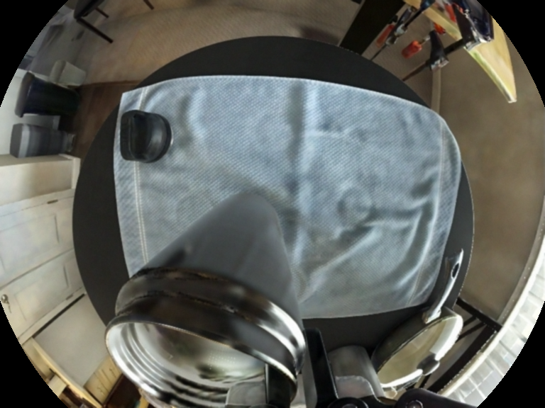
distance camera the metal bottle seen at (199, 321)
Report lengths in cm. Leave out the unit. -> 4.3
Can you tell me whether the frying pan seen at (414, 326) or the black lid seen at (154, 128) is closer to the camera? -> black lid
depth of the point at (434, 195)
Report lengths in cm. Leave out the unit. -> 27.9
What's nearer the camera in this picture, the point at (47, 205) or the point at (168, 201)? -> point at (168, 201)
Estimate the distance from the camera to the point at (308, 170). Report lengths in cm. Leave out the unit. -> 28.3
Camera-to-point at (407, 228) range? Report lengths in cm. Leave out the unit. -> 29.4
